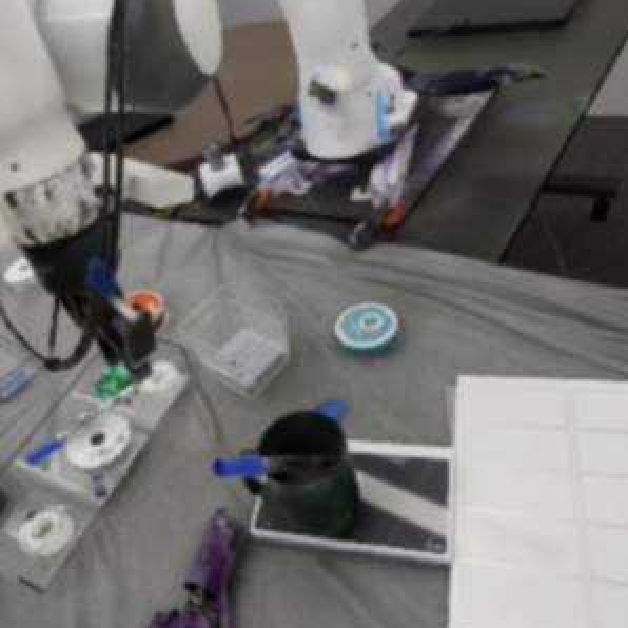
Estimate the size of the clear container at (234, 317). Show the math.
Actual size ~ 10.7 cm
Opposite edges: (203, 351), (262, 293)
Size in pixels = sqrt((262 - 203)**2 + (351 - 293)**2) = 83 px
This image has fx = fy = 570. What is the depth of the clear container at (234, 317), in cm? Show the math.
Depth = focal length * actual size / size in pixels = 570 * 10.7 / 83 = 73.5 cm
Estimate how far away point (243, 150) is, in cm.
122.2
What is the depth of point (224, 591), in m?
0.55
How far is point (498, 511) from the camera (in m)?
0.54
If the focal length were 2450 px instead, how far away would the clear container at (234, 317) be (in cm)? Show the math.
Depth = focal length * actual size / size in pixels = 2450 * 10.7 / 83 = 315.8 cm
